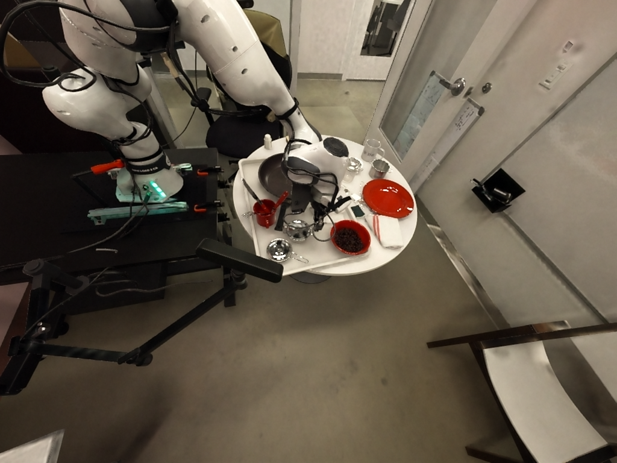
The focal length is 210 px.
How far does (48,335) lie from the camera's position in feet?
3.580

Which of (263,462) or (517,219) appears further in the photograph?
(517,219)

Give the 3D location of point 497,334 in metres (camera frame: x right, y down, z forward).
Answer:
(0.917, 0.499, 1.017)

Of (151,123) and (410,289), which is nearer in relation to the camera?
(151,123)

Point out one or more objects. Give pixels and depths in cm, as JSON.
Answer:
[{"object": "translucent mug", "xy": [372, 148], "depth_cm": 112.5}, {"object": "armchair", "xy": [564, 431], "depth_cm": 89.4}, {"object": "striped towel", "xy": [382, 226], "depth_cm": 89.9}, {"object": "red bowl", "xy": [363, 234], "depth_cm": 86.8}, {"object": "red oval plate", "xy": [388, 192], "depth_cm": 108.0}]

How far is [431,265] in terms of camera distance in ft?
5.678

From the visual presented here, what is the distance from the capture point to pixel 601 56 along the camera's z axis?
0.915 m

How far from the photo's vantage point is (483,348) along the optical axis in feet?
3.250

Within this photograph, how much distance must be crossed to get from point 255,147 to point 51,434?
156.8 centimetres

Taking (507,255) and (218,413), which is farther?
(507,255)

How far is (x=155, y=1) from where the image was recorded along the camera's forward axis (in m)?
0.309

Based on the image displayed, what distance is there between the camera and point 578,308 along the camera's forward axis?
110.1 cm

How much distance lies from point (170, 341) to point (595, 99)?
244.8cm

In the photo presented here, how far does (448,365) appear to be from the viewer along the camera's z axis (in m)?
1.337

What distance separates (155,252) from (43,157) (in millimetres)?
735

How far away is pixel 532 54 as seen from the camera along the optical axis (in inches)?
44.13

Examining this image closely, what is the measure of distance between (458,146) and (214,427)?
2.344 m

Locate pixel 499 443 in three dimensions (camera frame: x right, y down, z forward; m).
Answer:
(1.049, 1.165, 1.153)
